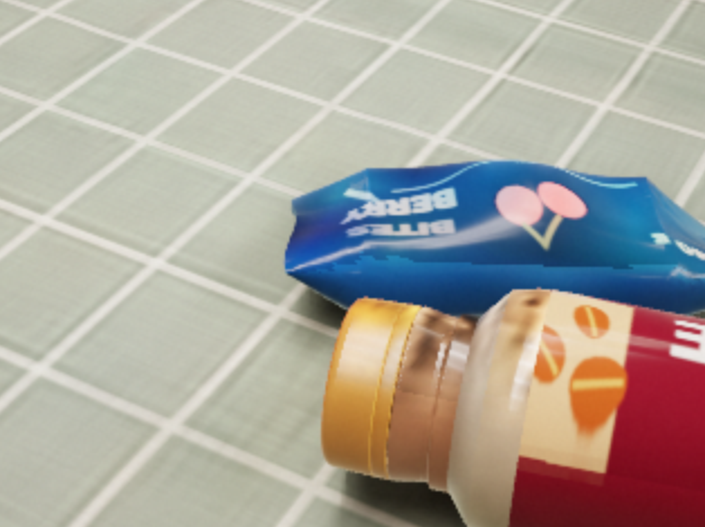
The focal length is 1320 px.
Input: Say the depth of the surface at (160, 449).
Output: 313 mm
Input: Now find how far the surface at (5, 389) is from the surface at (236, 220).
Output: 86 mm
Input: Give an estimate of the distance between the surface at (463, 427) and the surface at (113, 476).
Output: 88 mm
